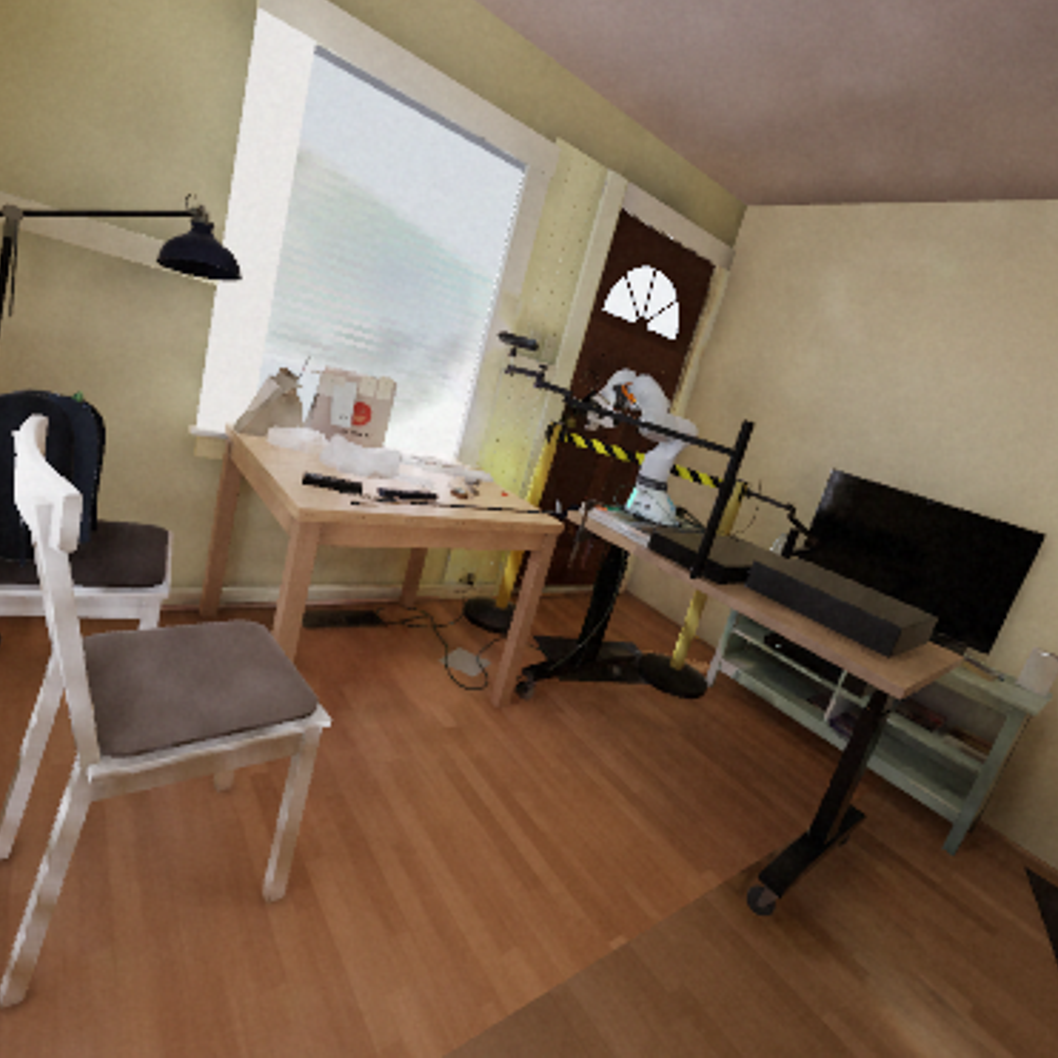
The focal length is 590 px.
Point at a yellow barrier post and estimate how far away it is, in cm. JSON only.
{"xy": [486, 605], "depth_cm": 293.3}
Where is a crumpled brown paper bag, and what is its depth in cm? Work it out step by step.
Location: (272, 406)
Edge pixels: (268, 373), (268, 427)
Span in pixels = 427 − 373 = 54 px
Actual span ≈ 18.5 cm
Depth = focal length × actual span ÷ span in pixels = 590 × 18.5 ÷ 54 = 202.1 cm
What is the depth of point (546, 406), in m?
3.009
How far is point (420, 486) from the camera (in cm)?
204.9
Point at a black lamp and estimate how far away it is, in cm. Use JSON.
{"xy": [181, 255], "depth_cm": 167.0}
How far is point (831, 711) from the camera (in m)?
2.515
